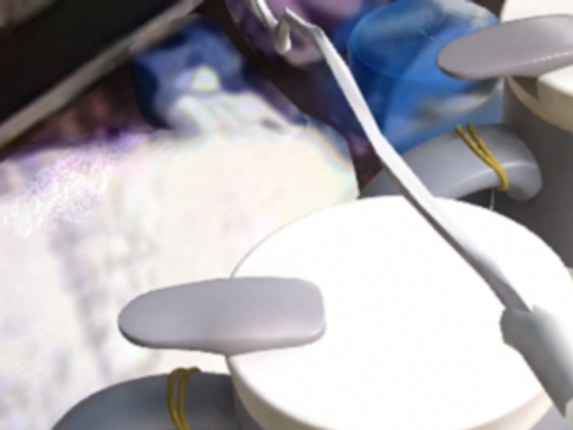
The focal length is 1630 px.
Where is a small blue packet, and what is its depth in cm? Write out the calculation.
Position in the image: (178, 78)
Edge pixels: (174, 130), (246, 59)
Apparent size = √((246 − 174)² + (130 − 59)²) = 101 px
Real size ≈ 5.7 cm
Depth = focal length × real size / apparent size = 1630 × 5.7 / 101 = 92.0 cm
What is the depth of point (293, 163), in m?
0.85
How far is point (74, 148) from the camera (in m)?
0.89
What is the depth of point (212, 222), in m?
0.82
